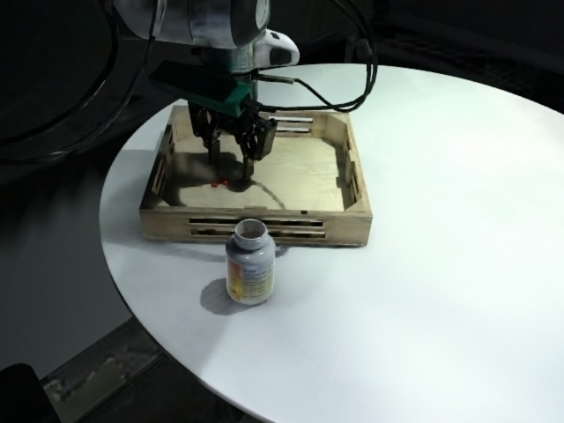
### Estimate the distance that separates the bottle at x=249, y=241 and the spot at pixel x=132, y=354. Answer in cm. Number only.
138.6

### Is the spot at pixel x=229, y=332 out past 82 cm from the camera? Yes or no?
No.

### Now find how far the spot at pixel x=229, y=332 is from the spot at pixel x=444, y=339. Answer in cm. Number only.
24.1

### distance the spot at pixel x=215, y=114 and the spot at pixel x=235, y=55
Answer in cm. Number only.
11.3

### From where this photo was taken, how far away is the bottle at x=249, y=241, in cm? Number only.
54.4

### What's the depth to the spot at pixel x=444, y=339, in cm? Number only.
57.3

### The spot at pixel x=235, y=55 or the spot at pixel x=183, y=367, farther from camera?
spot at pixel x=235, y=55

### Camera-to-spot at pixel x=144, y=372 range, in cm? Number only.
171.9

